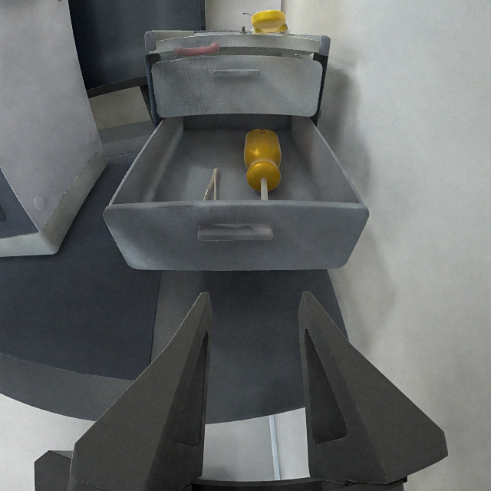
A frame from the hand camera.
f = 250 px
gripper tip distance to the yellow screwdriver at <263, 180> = 8cm
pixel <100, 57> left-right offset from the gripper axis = left: 22cm
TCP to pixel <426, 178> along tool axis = 3cm
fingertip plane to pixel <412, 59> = 6cm
